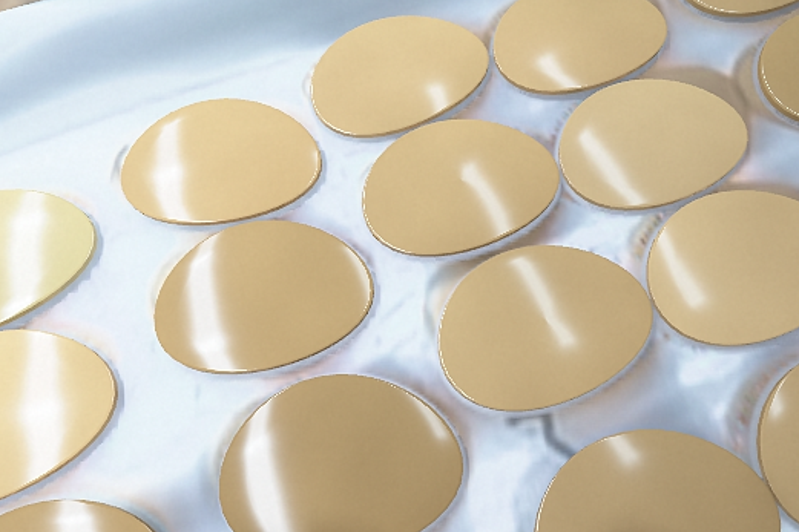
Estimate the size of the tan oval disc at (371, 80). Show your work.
Physical size ≈ 5.0 cm
Endpoints: (311, 101), (483, 44)
Size in the image = √((483 − 311)² + (101 − 44)²) = 181 px
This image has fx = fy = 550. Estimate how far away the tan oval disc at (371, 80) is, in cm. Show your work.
Distance = focal length × physical size ÷ size in the image = 550 × 5.0 ÷ 181 = 15.2 cm
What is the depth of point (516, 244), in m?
0.134
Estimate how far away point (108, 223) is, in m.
0.136
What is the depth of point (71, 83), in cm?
14.4
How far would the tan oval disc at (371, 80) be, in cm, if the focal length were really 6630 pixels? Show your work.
Distance = focal length × physical size ÷ size in the image = 6630 × 5.0 ÷ 181 = 183.1 cm
